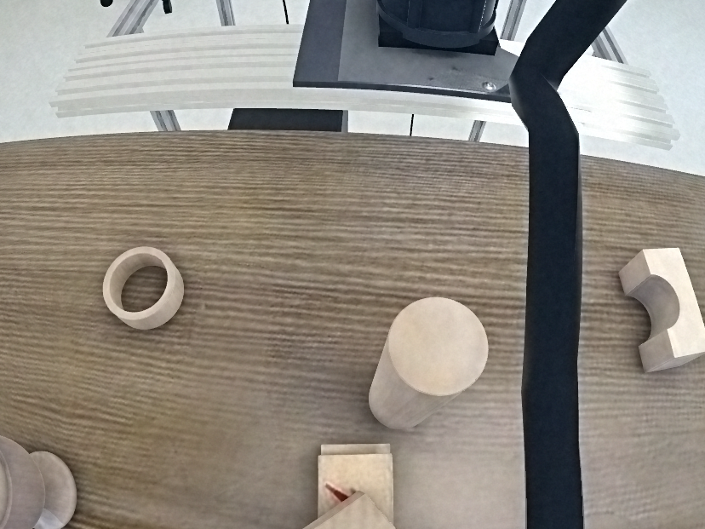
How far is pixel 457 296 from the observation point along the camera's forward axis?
0.767 feet

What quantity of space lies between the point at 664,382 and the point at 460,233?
0.484 feet

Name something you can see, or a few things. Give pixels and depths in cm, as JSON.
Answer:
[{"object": "wooden egg cup", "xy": [39, 505], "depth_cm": 14.5}, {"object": "cylinder", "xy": [444, 348], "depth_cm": 12.8}, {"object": "ring", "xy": [112, 301], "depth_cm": 21.2}, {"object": "wooden block", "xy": [673, 332], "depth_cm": 19.4}]

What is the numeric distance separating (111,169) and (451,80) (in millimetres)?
233

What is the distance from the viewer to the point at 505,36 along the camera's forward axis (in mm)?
685

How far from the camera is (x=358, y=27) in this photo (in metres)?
0.32

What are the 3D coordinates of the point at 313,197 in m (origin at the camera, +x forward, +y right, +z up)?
(0.259, -0.022, 0.038)

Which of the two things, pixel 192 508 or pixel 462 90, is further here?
pixel 462 90

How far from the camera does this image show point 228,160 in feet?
0.89

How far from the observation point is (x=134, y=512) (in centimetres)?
18.0

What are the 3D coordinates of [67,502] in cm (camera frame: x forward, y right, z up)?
(17.4, -13.9, -11.6)

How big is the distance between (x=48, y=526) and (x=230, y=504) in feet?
0.32

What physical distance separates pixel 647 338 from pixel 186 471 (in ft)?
0.83

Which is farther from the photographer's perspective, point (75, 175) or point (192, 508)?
point (75, 175)

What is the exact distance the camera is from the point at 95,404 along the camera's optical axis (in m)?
0.20

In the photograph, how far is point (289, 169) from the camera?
0.877ft

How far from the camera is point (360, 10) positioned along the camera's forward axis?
32.6cm

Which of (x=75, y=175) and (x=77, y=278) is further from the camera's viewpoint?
(x=75, y=175)
